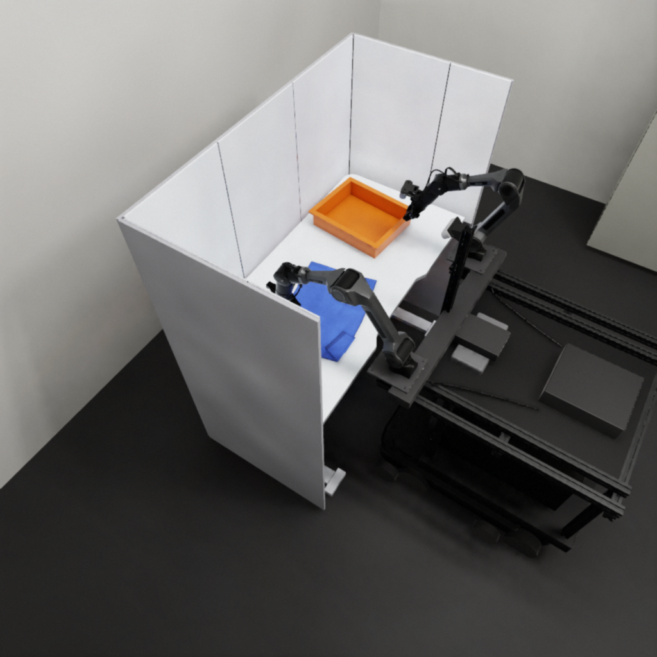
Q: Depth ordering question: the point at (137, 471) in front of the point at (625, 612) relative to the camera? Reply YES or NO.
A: NO
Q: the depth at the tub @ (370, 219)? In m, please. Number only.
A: 2.33
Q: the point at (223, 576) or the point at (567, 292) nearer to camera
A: point at (223, 576)
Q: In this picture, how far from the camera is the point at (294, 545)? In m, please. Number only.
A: 2.22
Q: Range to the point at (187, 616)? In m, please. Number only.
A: 2.07
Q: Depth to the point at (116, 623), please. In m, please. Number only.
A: 2.06
